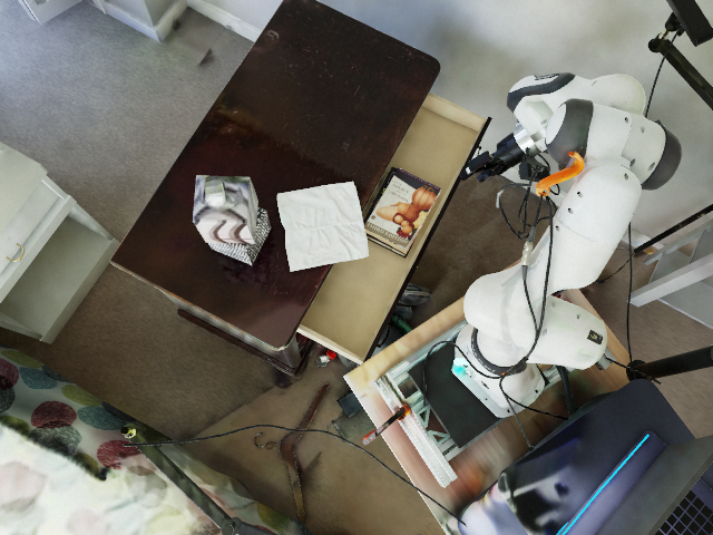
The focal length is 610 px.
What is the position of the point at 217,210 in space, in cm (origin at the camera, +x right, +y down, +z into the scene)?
(-28.9, -11.9, 127.5)

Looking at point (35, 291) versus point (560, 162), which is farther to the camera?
point (35, 291)

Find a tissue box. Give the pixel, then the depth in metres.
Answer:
(224,216), 1.271 metres

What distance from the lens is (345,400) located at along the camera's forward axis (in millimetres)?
2096

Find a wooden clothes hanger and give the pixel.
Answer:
[287,448]

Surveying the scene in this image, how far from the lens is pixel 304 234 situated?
1535 mm

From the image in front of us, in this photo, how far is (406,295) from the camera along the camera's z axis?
223.1cm

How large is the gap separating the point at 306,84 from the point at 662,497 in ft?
4.140

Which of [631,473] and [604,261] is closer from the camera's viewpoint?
[604,261]

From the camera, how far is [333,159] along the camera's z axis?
5.251 ft

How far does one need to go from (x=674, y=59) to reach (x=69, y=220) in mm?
1985

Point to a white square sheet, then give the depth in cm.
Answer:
(325, 230), 154.2 cm

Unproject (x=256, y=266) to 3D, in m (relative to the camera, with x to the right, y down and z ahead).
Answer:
(-0.246, -0.001, 1.512)

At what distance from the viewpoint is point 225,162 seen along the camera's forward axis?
1582 millimetres

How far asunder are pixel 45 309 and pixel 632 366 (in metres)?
1.885

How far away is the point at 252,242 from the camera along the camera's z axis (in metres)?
1.382

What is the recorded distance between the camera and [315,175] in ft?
5.203

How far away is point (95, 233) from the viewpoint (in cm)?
223.3

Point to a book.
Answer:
[391,220]

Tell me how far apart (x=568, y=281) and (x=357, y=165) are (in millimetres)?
757

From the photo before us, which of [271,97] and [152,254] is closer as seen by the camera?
[152,254]
